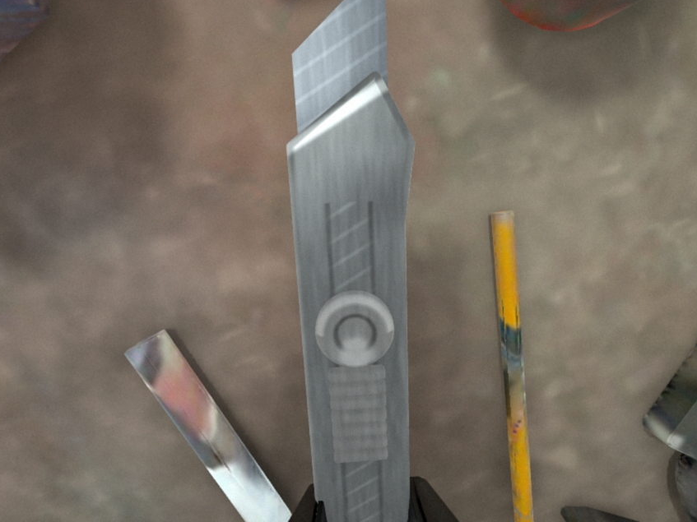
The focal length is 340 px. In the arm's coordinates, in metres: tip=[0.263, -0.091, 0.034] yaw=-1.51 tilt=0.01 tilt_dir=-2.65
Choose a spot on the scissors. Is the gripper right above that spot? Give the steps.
Scissors: pixel (693, 497)
Going straight down, the gripper lands at: (356, 381)
Offset right in the picture ~ 0.137 m
Offset up in the picture ~ -0.055 m
Picture right, in the arm's axes = (cos(yaw), sin(yaw)) = (cos(-1.51), sin(-1.51)) = (0.061, -0.998)
Picture up, in the arm's axes = (-sin(yaw), cos(yaw)) = (0.998, 0.061)
Move = offset right * picture right + offset up * picture up = 0.137 * (0.061, -0.998) + (-0.055) * (0.998, 0.061) = (-0.047, -0.140) m
New position = tip + move = (0.263, -0.091) + (-0.047, -0.140) = (0.216, -0.231) m
Distance to move = sqrt((-0.047)**2 + (-0.140)**2) = 0.148 m
Lined up (within 0.02 m)? 0.148 >= 0.02, so no
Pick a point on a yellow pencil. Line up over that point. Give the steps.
Yellow pencil: pixel (514, 381)
Going straight down, the gripper lands at: (356, 381)
Offset right in the picture ~ 0.061 m
Offset up in the picture ~ 0.000 m
Picture right, in the arm's axes = (cos(yaw), sin(yaw)) = (cos(-1.51), sin(-1.51)) = (0.061, -0.998)
Picture up, in the arm's axes = (-sin(yaw), cos(yaw)) = (0.998, 0.061)
Move = offset right * picture right + offset up * picture up = 0.061 * (0.061, -0.998) + 0.000 * (0.998, 0.061) = (0.004, -0.061) m
New position = tip + move = (0.263, -0.091) + (0.004, -0.061) = (0.267, -0.152) m
Distance to move = sqrt(0.004**2 + (-0.061)**2) = 0.061 m
Already lined up (within 0.02 m)? 0.061 >= 0.02, so no
